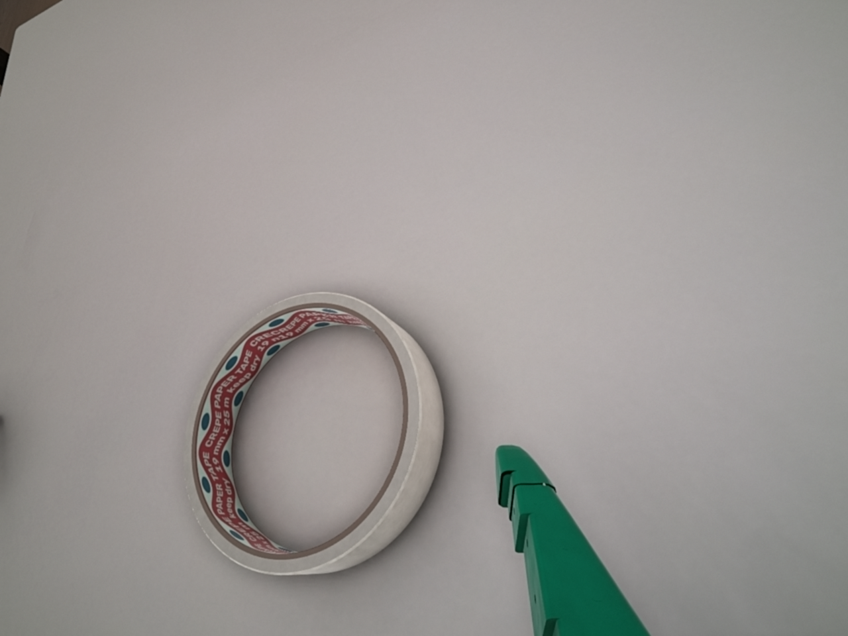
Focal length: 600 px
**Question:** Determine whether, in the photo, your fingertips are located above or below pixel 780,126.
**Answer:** The fingertips appear below pixel 780,126 in the photo.

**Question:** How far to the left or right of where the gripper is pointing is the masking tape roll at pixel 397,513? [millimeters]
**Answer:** Best guess: 10 mm to the left.

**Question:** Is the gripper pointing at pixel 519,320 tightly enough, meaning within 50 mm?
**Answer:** Yes

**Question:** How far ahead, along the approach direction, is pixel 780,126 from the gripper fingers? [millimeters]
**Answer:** It's 96 mm.

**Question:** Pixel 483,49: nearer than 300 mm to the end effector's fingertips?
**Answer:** Yes

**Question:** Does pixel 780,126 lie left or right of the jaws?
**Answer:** I'd say right.

